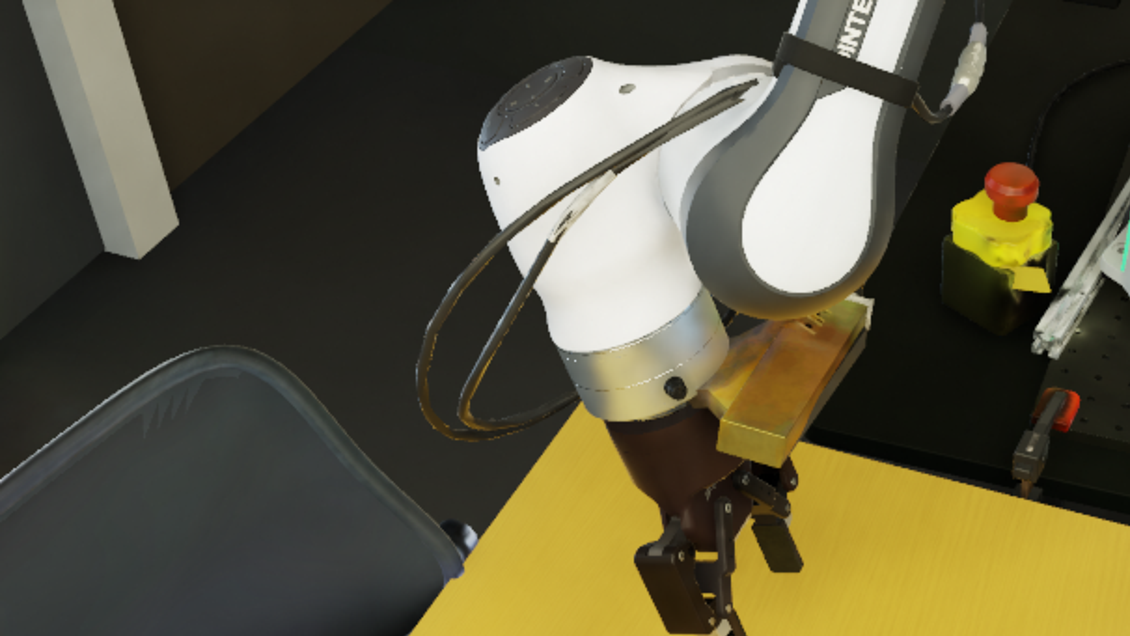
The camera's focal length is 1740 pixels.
Width-wise, the stop button located at (998,226) comes in at 9 centimeters.
Based on the photo, the length of the stop button located at (998,226) is estimated at 13 centimeters.
Relative to the camera, the stop button located at (998,226) sits at a depth of 131 centimeters.
